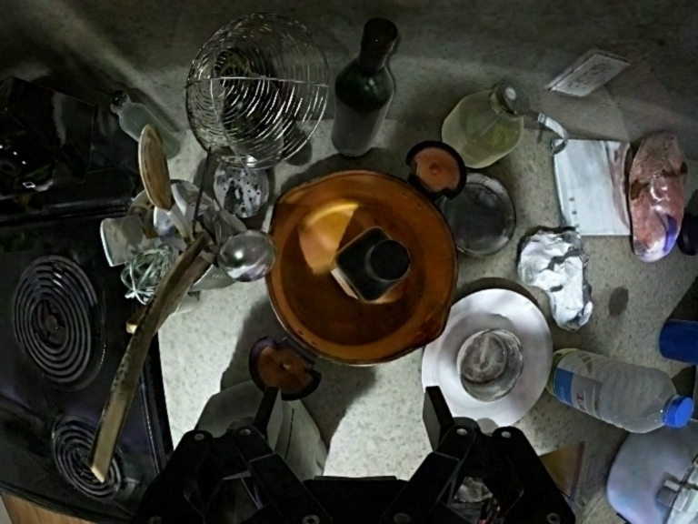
Seen from the camera, the grey spatula at (132, 230) lies at a depth of 34 centimeters.
From where the picture was taken, the dark bottle at (362, 77) is about 33 centimeters away.
The distance from the camera to the metal ladle at (243, 256) is 32 centimeters.
In this image, the depth of the point at (60, 105) is roughly 26 centimeters.
From the lens, the wire sieve at (244, 19) is about 23 centimeters away.
As the crow flies, the steel skimmer at (228, 202) to the dark bottle at (362, 77) is 18 centimeters.
